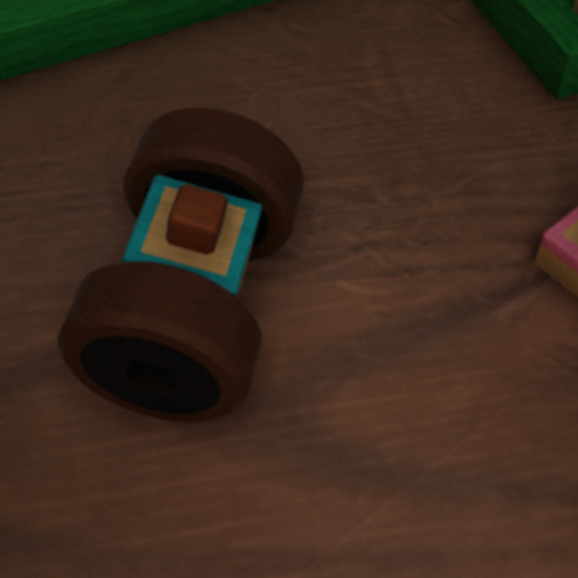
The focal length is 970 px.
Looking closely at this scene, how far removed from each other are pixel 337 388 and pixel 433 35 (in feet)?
0.516

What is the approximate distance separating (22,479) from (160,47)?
177 millimetres

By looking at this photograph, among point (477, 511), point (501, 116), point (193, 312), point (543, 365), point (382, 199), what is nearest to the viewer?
point (193, 312)

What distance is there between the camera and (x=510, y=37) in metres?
0.358

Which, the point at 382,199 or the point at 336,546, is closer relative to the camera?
the point at 336,546

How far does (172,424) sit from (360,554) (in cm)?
6.3

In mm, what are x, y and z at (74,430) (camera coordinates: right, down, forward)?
(-60, 40, 273)

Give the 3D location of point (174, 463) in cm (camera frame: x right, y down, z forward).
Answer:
(-3.1, 4.8, 26.7)

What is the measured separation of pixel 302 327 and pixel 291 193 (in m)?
0.042

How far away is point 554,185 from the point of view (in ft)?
1.061

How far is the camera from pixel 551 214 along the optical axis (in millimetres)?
316

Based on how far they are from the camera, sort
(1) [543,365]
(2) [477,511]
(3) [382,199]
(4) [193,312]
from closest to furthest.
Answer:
(4) [193,312], (2) [477,511], (1) [543,365], (3) [382,199]

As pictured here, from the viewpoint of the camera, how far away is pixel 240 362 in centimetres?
24.3

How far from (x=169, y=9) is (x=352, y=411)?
0.175m

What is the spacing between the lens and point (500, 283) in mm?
301

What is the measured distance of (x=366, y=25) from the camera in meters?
0.371

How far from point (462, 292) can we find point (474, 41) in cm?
11.6

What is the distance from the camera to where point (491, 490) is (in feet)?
0.860

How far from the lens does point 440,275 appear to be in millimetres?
303

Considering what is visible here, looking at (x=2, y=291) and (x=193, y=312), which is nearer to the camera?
(x=193, y=312)

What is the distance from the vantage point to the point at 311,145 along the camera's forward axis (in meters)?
0.335

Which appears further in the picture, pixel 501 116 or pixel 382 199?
pixel 501 116

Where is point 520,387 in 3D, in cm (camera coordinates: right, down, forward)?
(6.6, 2.8, 28.0)
